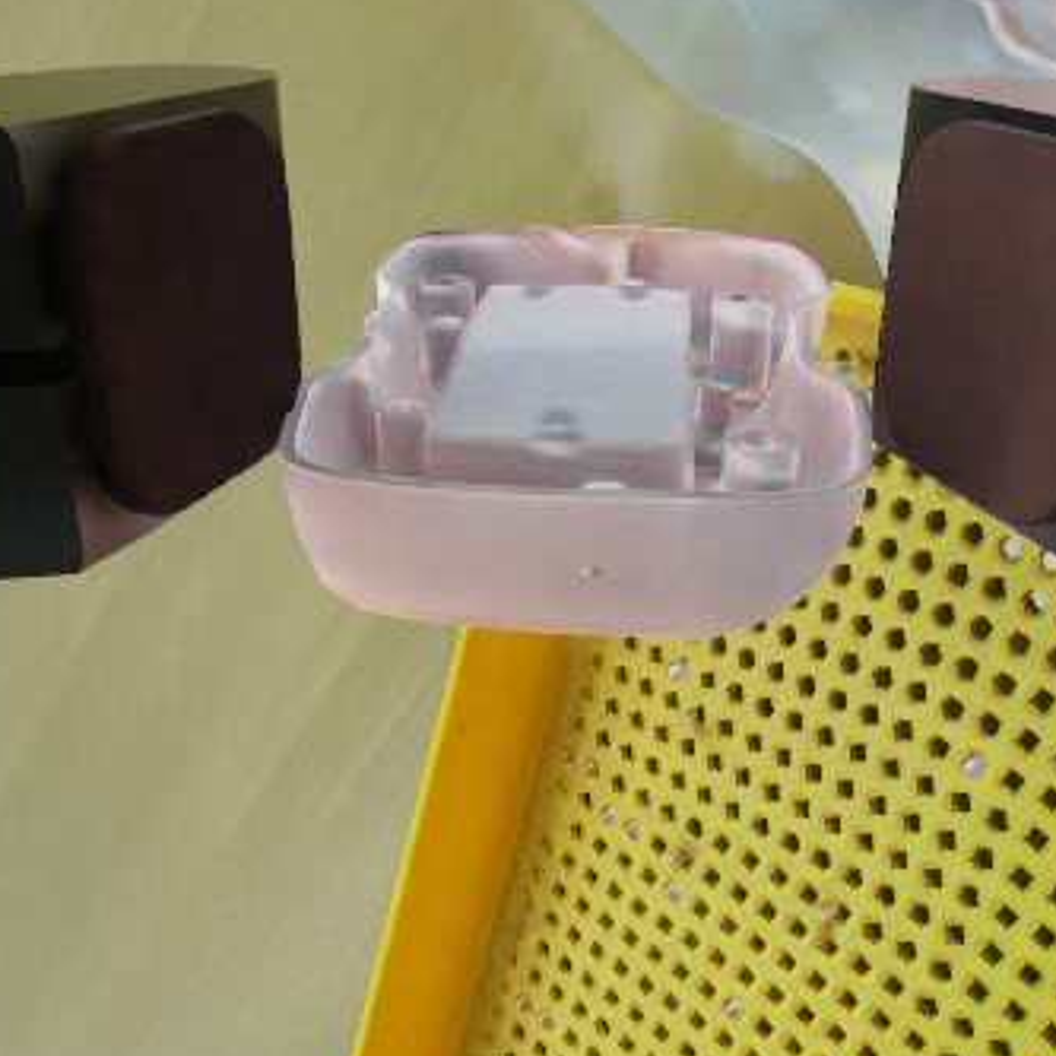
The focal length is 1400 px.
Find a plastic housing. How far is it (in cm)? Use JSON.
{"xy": [486, 480], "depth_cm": 13.7}
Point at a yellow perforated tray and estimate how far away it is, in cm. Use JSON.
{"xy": [496, 876], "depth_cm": 30.7}
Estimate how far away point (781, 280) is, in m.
0.189
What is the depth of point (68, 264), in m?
0.100
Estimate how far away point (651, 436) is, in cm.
13.6
